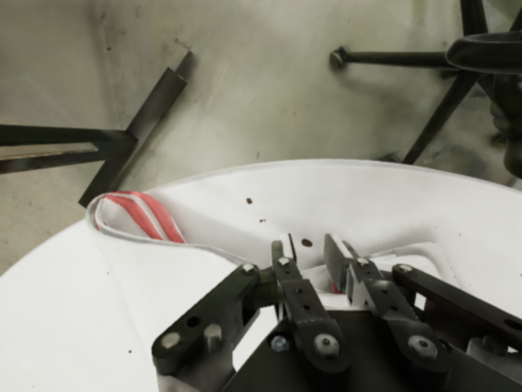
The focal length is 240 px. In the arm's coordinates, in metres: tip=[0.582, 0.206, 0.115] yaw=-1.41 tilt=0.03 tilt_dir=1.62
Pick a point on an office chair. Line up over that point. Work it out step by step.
Office chair: at (502, 64)
Where the gripper would land: (301, 232)
Offset right in the image ≈ 0.300 m
Offset up in the image ≈ 0.171 m
Image right, in the arm's axes = (cos(yaw), sin(yaw)) = (cos(-1.41), sin(-1.41)) = (0.160, -0.987)
Image up, in the arm's axes = (-sin(yaw), cos(yaw)) = (0.987, 0.160)
Move = offset right × image right + offset up × image up = 0.300 × (0.160, -0.987) + 0.171 × (0.987, 0.160) = (0.217, -0.269) m
Goal = tip + move = (0.582, 0.206) + (0.217, -0.269) = (0.799, -0.063) m
Distance to move = √(0.217² + (-0.269)²) = 0.346 m
Lined up to begin with (within 0.02 m)? 0.346 ≥ 0.02, so no
